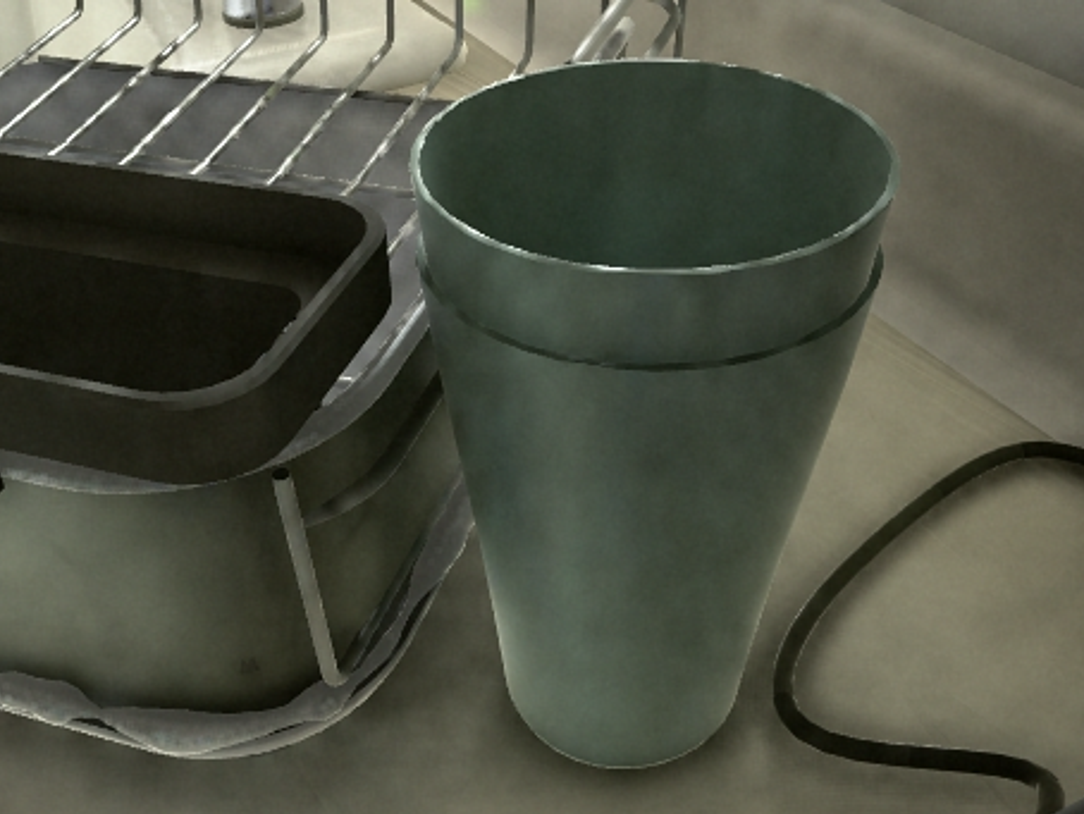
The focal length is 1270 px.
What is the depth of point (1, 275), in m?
0.273
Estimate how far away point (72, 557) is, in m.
0.239
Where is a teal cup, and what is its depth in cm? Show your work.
Pixel: (562, 208)
Edges: (655, 60), (655, 763)
Size in pixels = 763 - 60 = 703 px
Actual size ≈ 15.6 cm
Distance from the camera = focal length * actual size / size in pixels = 1270 * 15.6 / 703 = 28.2 cm
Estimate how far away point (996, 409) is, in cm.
41.0
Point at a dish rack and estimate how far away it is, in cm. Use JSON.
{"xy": [70, 282], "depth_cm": 26.8}
